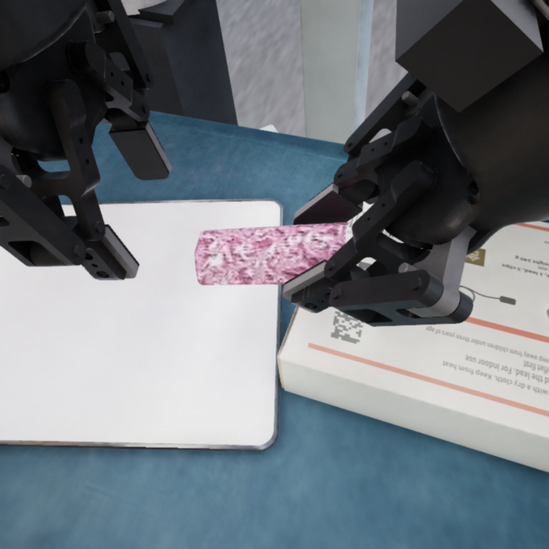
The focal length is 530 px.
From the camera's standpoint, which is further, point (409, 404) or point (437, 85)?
point (409, 404)

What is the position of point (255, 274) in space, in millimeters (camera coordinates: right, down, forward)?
(-10, 0, 291)

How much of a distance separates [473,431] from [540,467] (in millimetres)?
49

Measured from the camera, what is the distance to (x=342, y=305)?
0.751 feet

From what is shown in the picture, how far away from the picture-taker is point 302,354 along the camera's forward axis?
0.350 metres

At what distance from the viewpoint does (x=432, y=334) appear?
1.148ft

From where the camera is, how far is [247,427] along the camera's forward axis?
1.193 ft

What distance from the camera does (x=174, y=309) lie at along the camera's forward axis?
1.377 feet

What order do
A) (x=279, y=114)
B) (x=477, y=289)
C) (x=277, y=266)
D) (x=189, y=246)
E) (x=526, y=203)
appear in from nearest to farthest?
(x=526, y=203), (x=277, y=266), (x=477, y=289), (x=189, y=246), (x=279, y=114)

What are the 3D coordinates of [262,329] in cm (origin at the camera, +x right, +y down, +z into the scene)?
(-0.9, 4.2, 40.3)

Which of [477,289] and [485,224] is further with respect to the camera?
[477,289]

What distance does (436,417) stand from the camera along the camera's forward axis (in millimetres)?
336

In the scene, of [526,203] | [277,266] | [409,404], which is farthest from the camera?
[409,404]

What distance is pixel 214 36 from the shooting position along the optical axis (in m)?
0.776

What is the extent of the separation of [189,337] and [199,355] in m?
0.017

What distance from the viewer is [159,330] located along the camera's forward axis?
41.0cm

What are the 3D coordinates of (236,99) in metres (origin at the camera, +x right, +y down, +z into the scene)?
(-0.120, -0.549, 1.668)

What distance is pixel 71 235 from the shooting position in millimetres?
223

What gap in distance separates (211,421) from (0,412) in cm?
15.5

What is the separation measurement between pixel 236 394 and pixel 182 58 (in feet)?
1.680

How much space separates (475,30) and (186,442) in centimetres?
31.0

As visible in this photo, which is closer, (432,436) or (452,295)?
(452,295)

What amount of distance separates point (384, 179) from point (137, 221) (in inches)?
11.22
